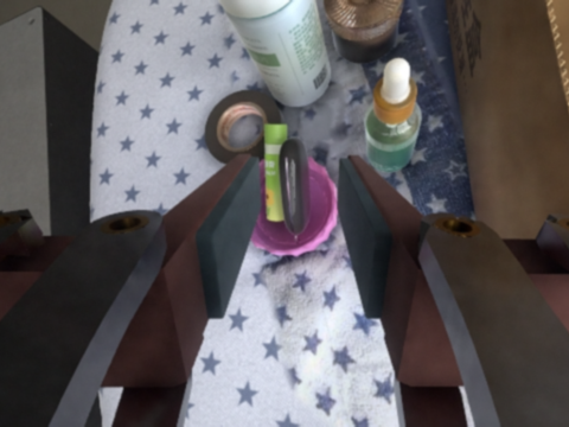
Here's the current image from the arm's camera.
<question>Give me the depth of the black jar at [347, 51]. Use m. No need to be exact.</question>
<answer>0.21</answer>
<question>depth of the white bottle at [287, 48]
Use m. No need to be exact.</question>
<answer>0.17</answer>
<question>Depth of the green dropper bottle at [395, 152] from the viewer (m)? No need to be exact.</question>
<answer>0.17</answer>
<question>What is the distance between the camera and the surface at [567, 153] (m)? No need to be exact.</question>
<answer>0.09</answer>
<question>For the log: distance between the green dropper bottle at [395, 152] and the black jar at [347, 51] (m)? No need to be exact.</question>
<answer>0.10</answer>
